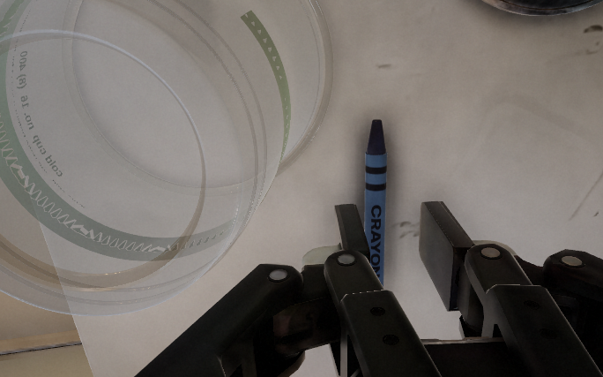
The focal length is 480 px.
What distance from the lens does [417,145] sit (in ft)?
0.608

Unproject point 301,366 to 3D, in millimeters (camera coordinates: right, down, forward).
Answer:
(0, 82, 219)

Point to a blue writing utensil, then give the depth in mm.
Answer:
[371, 157], 179 mm

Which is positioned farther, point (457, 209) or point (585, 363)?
point (457, 209)

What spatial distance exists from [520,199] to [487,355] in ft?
0.377

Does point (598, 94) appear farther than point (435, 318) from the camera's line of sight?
No

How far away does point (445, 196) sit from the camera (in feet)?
0.632

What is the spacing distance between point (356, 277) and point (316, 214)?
0.077 m

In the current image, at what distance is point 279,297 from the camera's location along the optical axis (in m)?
0.114

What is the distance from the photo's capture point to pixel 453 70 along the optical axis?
176 mm

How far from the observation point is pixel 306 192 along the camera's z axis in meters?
0.191

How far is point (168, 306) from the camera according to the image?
0.680 feet

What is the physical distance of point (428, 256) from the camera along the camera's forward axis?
0.162 metres

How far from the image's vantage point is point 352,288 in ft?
0.372

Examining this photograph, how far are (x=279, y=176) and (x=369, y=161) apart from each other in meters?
0.036

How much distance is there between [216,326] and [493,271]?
68 millimetres

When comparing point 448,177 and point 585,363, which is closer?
point 585,363

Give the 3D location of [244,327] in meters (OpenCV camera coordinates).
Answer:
(-0.012, 0.030, 0.103)
